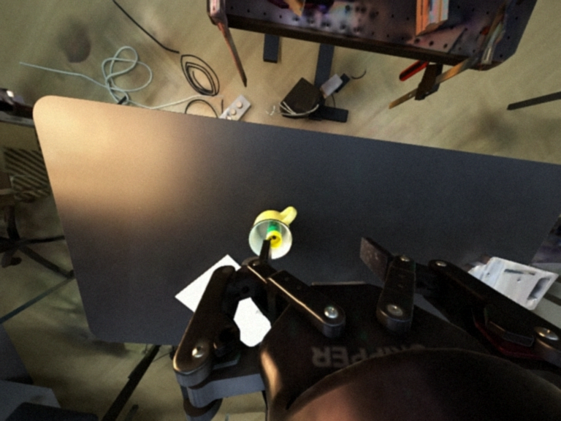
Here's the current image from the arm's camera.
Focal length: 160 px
Estimate, in the real 3D scene, the distance from the point at (x=277, y=325) to the point at (x=45, y=201). Answer: 193.1 centimeters.
Pick the nearer of the point at (x=277, y=325) and the point at (x=45, y=201). Answer: The point at (x=277, y=325).
which one is more distant the point at (x=266, y=219) or the point at (x=149, y=22) Answer: The point at (x=149, y=22).
Need depth of the point at (x=245, y=191) from the camera. Answer: 40.4 centimeters.
What's the camera's distance to the point at (x=548, y=42)? Answer: 94.3 centimeters.
Range to the point at (x=375, y=137)? Answer: 106.2 centimeters.
